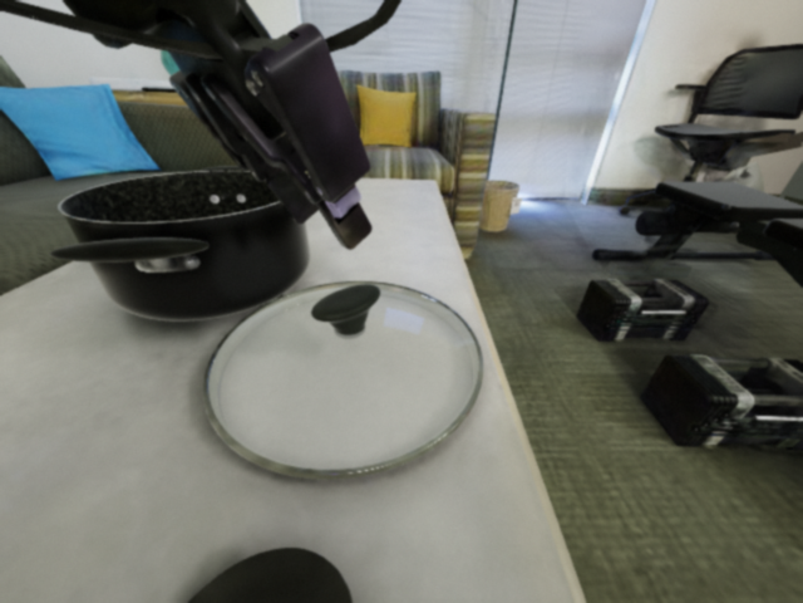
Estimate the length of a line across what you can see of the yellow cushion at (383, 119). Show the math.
Actual span ≈ 24.1 cm
Edges: (381, 144), (386, 92)
Span in pixels = sqrt((386 - 381)^2 + (144 - 92)^2) = 52 px
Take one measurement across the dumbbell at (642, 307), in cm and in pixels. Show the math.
Actual span ≈ 19.0 cm
Edges: (642, 280), (642, 337)
Span in pixels = 337 - 280 = 57 px
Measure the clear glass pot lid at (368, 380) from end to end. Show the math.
Actual span ≈ 21.8 cm
Edges: (203, 380), (483, 380)
Span in pixels = 483 - 203 = 280 px
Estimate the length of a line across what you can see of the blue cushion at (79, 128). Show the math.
Actual span ≈ 27.0 cm
Edges: (79, 85), (81, 175)
Span in pixels = sqrt((81 - 79)^2 + (175 - 85)^2) = 90 px
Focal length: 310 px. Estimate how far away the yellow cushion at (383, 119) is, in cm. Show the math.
Distance from the camera = focal length * actual span / span in pixels = 310 * 24.1 / 52 = 143.7 cm
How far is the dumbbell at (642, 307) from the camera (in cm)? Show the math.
Distance from the camera = focal length * actual span / span in pixels = 310 * 19.0 / 57 = 103.3 cm
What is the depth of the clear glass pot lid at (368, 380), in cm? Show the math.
Distance from the camera = focal length * actual span / span in pixels = 310 * 21.8 / 280 = 24.1 cm
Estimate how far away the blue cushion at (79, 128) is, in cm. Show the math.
Distance from the camera = focal length * actual span / span in pixels = 310 * 27.0 / 90 = 93.0 cm
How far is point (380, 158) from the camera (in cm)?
131.0
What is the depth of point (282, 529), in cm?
17.3
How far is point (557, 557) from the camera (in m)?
0.17
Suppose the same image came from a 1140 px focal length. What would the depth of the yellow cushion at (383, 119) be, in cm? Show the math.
Distance from the camera = focal length * actual span / span in pixels = 1140 * 24.1 / 52 = 528.3 cm
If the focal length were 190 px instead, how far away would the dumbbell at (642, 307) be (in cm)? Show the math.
Distance from the camera = focal length * actual span / span in pixels = 190 * 19.0 / 57 = 63.3 cm
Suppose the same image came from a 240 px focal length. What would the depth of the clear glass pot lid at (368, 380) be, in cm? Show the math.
Distance from the camera = focal length * actual span / span in pixels = 240 * 21.8 / 280 = 18.7 cm
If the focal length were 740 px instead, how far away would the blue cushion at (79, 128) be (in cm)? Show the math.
Distance from the camera = focal length * actual span / span in pixels = 740 * 27.0 / 90 = 222.0 cm
